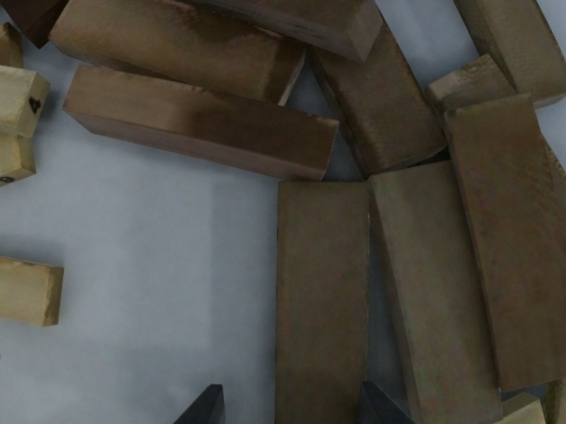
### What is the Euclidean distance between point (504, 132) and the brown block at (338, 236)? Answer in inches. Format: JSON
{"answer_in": 1.9}

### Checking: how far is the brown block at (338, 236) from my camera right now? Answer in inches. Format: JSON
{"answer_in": 4.5}

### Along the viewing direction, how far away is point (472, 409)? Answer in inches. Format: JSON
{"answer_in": 4.3}

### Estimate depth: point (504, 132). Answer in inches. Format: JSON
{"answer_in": 4.1}

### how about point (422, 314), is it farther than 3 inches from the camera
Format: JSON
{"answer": true}

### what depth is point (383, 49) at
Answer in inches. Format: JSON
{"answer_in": 4.8}

